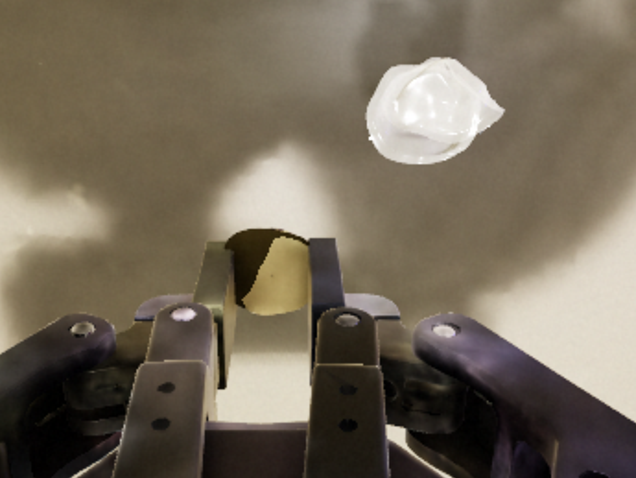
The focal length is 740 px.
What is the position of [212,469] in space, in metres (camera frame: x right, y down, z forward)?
(-0.016, 0.034, 0.111)

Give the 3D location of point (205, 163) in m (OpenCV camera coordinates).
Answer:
(-0.046, -0.031, 0.302)

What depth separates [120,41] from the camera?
281 mm

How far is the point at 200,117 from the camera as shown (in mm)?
294

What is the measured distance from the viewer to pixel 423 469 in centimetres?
11.2

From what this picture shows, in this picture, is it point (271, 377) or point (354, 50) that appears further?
point (271, 377)

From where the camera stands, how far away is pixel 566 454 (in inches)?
4.42

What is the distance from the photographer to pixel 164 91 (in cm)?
28.9

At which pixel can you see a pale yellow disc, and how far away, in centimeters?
[281,257], 18.6 centimeters

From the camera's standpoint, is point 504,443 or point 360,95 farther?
point 360,95

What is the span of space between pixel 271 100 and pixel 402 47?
2.17 inches

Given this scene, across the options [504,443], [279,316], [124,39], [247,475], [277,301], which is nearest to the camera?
[247,475]

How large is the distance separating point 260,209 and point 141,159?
0.053 meters

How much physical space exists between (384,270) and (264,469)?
217 millimetres

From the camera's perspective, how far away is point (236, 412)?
35.3 centimetres

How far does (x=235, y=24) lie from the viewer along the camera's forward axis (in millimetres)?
280

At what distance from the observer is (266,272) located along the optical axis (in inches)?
7.37

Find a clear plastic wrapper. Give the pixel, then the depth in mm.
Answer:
(430, 130), 259 mm

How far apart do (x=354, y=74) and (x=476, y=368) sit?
0.179 meters
